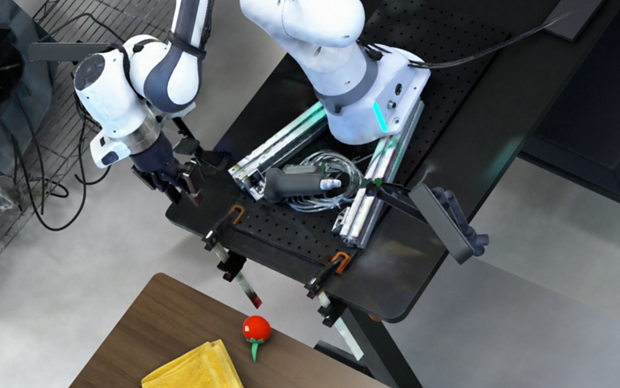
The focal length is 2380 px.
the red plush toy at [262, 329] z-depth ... 446 cm
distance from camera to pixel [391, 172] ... 449 cm
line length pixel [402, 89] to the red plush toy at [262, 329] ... 53 cm
